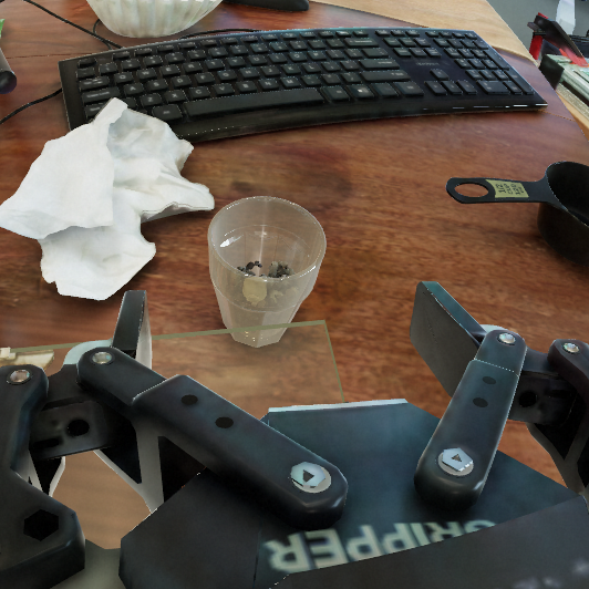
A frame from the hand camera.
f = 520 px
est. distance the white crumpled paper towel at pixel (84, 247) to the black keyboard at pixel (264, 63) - 9.6 inches
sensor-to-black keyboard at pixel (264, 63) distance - 16.1 inches
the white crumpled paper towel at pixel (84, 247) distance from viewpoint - 10.2 inches
